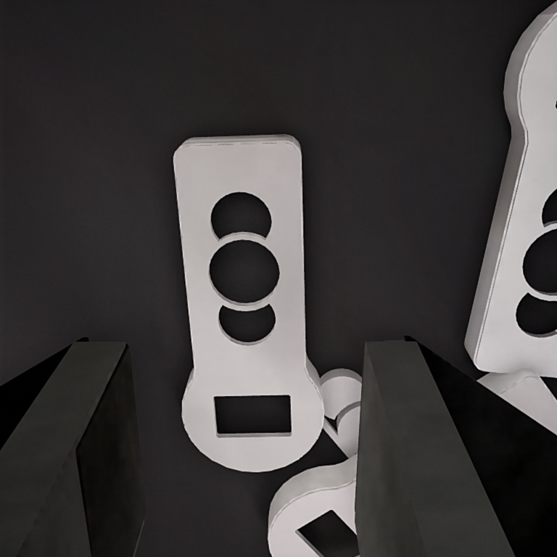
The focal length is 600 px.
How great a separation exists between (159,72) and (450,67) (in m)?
0.04

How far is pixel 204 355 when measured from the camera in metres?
0.10

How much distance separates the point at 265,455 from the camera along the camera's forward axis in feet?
0.34

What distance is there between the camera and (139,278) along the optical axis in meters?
0.10

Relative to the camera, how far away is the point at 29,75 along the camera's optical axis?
0.09 m

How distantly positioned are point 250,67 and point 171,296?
0.04 meters

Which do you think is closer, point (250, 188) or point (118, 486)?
point (118, 486)

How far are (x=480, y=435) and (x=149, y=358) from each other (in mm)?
65

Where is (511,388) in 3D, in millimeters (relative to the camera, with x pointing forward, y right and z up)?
(95, 37, -17)

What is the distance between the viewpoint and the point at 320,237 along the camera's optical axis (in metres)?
0.10

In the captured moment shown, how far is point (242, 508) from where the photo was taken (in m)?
0.12

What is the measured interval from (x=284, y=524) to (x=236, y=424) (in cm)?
1.9

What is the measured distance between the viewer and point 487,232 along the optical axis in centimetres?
9.5

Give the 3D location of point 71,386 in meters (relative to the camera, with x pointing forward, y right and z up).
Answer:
(0.061, -0.021, -0.011)

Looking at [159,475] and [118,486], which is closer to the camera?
[118,486]

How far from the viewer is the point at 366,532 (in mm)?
69

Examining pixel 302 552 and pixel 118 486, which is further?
pixel 302 552
